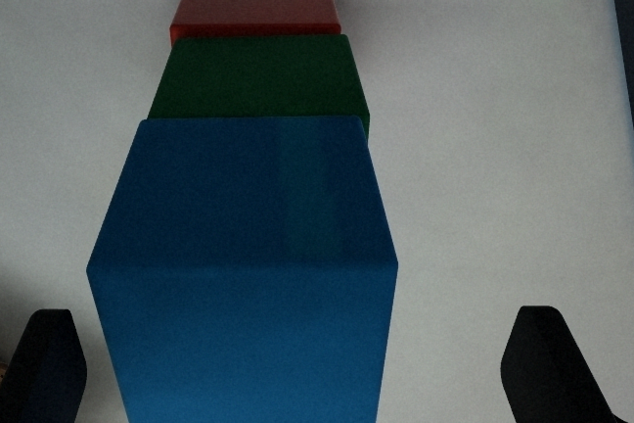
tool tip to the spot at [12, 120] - 168 millimeters
